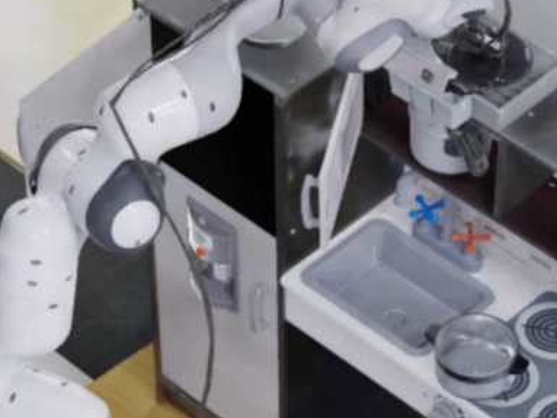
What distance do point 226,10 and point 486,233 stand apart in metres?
0.758

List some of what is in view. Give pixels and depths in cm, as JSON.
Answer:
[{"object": "sink basin", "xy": [403, 271], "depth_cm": 437.9}, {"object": "grey pot", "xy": [490, 370], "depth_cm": 414.5}, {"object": "microwave door", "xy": [343, 133], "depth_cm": 404.2}]

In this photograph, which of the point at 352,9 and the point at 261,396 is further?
the point at 261,396

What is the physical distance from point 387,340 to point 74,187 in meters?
0.774

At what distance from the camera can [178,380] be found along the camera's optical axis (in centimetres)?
471.5

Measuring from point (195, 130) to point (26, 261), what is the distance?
26.9cm

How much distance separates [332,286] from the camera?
434.4 cm

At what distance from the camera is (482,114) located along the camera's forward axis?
3969mm

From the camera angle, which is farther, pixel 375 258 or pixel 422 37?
pixel 375 258

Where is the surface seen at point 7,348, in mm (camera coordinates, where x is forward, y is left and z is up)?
(3639, 346, -179)

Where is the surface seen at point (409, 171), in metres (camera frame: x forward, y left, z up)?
(4.217, -0.194, 0.056)

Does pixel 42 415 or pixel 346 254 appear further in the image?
pixel 346 254

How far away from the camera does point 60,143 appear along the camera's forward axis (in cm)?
363.6

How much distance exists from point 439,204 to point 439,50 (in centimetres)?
31.9

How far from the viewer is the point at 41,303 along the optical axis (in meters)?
3.605

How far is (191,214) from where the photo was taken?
4.368 meters

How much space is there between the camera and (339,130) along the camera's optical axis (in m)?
4.009

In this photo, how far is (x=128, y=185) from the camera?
3.538 metres
